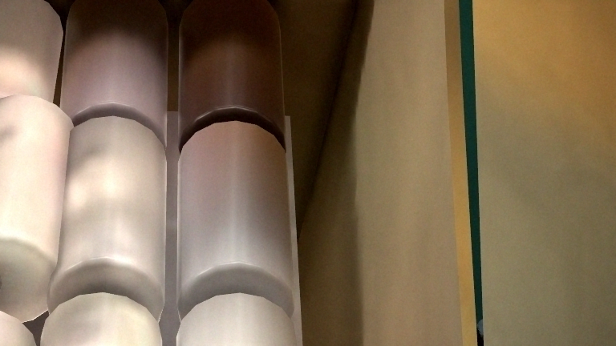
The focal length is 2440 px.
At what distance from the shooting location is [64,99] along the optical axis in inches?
39.91

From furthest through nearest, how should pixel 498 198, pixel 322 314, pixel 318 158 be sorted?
pixel 318 158 > pixel 322 314 > pixel 498 198

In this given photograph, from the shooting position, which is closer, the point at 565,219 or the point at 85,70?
the point at 565,219

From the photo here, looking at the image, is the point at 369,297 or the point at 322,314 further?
the point at 322,314

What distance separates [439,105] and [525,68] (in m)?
0.04

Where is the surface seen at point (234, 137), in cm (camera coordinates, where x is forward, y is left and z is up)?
(97.9, 2.9, 1.4)

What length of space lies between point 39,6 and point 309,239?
172 millimetres

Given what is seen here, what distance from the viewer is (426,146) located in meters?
0.81

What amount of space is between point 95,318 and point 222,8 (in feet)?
0.71

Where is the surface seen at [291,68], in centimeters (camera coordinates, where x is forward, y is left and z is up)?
(111.1, 0.7, 4.8)

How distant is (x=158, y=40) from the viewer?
104.8 centimetres

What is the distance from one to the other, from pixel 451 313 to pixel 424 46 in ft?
0.51

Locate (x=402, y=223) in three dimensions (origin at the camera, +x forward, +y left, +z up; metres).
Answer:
(0.855, -0.033, -0.018)

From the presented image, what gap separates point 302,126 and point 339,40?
51 millimetres

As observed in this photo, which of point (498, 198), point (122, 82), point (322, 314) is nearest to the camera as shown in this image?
point (498, 198)

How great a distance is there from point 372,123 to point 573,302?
0.24 meters

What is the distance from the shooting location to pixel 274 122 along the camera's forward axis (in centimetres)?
100.2

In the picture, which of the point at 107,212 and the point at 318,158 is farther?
the point at 318,158

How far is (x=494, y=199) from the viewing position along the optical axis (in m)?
0.75

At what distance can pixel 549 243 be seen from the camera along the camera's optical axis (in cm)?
76.2

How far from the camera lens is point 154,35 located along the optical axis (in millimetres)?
1046

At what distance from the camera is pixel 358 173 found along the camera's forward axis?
1.01 meters

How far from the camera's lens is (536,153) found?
2.583 ft
